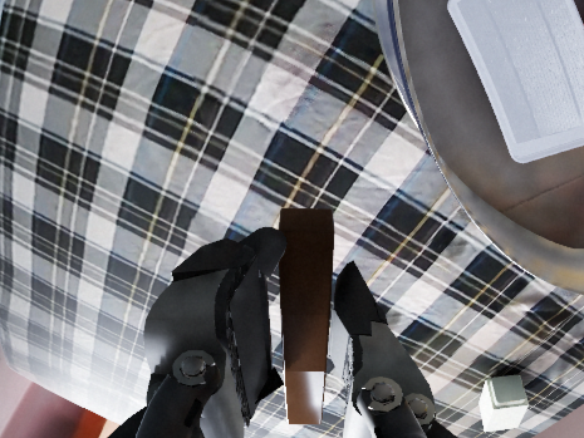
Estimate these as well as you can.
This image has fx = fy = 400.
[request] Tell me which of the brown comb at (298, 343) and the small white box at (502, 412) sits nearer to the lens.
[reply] The brown comb.
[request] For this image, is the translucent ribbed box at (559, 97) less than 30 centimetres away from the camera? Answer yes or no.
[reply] Yes.
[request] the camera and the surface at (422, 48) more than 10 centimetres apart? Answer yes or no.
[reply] Yes.
